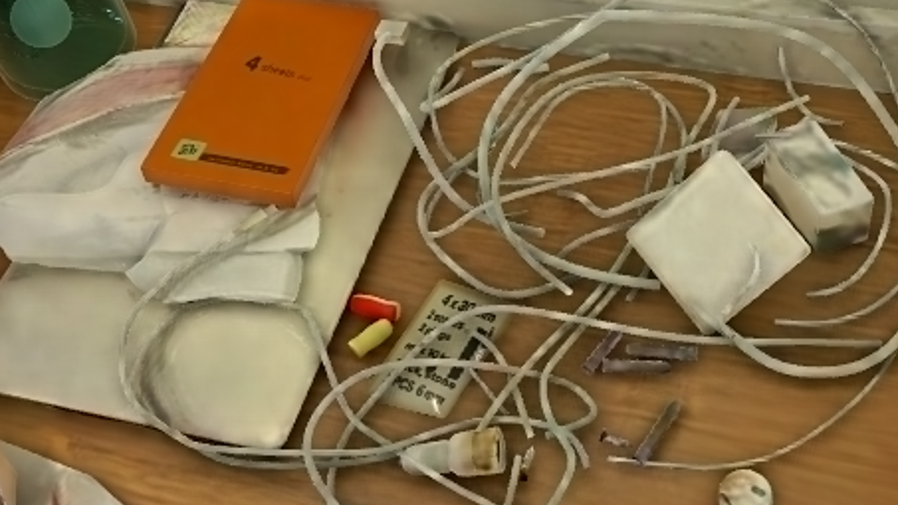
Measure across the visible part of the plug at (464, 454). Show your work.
Real size ~ 4.4 cm
Opposite edges: (418, 461), (505, 448)
Size in the image = sqrt((505 - 418)**2 + (461 - 448)**2) = 88 px
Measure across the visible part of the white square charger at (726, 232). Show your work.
Real size ~ 7.1 cm
Opposite edges: (664, 284), (768, 198)
Size in the image = sqrt((768 - 664)**2 + (284 - 198)**2) = 135 px
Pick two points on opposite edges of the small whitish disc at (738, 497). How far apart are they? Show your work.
Real size ~ 2.6 cm
Opposite edges: (718, 497), (773, 497)
Size in the image = 773 - 718 = 55 px
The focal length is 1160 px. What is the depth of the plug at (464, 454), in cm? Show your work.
Distance = focal length * real size / size in the image = 1160 * 4.4 / 88 = 58.0 cm
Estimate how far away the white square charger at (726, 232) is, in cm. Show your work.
Distance = focal length * real size / size in the image = 1160 * 7.1 / 135 = 61.0 cm
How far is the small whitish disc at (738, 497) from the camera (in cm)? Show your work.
Distance = focal length * real size / size in the image = 1160 * 2.6 / 55 = 54.8 cm
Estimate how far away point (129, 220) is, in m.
0.680
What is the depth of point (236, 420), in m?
0.608
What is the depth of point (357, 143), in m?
0.722
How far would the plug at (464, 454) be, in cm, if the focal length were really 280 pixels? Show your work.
Distance = focal length * real size / size in the image = 280 * 4.4 / 88 = 14.0 cm
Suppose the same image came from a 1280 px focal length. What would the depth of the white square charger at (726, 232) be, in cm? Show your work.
Distance = focal length * real size / size in the image = 1280 * 7.1 / 135 = 67.3 cm
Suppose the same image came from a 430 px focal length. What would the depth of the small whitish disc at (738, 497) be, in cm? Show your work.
Distance = focal length * real size / size in the image = 430 * 2.6 / 55 = 20.3 cm
